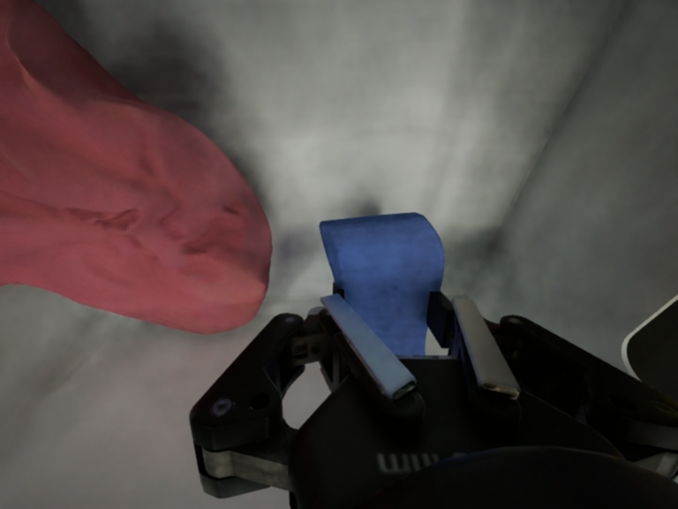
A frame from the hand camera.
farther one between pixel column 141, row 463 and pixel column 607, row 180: pixel column 141, row 463
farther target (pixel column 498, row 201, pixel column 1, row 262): pixel column 498, row 201
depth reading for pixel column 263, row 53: 12.9 cm
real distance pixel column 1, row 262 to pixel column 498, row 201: 29.9 cm
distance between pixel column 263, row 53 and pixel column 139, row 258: 12.6 cm
